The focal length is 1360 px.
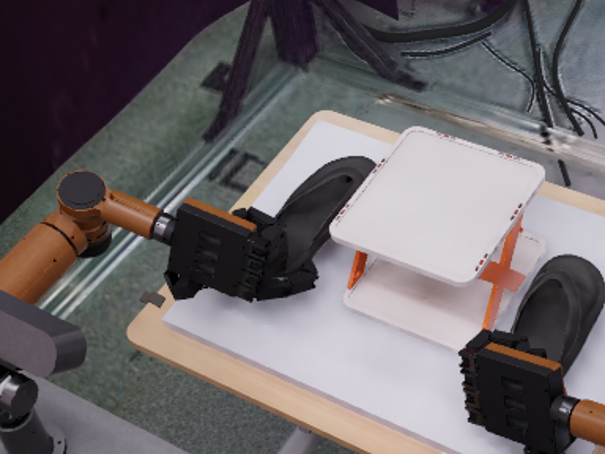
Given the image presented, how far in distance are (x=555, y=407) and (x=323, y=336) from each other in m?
0.47

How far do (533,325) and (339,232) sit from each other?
31.7cm

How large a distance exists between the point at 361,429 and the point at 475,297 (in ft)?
0.92

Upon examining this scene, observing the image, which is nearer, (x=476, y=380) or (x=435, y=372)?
(x=476, y=380)

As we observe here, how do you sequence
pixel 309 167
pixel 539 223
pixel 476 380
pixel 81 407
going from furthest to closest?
pixel 309 167 → pixel 539 223 → pixel 476 380 → pixel 81 407

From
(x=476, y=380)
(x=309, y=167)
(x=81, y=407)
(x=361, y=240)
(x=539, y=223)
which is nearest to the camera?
(x=81, y=407)

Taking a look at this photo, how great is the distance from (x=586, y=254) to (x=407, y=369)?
0.35 meters

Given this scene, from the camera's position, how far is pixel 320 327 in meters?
2.12

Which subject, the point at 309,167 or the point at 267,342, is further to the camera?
the point at 309,167

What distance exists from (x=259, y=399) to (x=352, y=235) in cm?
29.2

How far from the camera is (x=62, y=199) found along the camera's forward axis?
6.831 feet

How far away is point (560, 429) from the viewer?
5.858 feet

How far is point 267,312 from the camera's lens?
216.0cm

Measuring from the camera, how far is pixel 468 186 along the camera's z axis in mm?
2046

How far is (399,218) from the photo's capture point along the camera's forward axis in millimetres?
2022

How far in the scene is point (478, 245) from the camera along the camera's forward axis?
196.4cm

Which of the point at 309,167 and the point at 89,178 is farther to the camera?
the point at 309,167

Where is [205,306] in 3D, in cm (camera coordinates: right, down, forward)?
(-15.6, 12.8, 218.8)

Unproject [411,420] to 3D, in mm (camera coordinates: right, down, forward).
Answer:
(159, 281, 1980)

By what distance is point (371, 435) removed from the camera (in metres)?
2.00

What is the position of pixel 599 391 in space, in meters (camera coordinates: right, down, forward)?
(0.429, 0.238, 1.967)

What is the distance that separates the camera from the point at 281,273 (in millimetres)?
2129

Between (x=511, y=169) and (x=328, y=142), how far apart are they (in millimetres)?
448
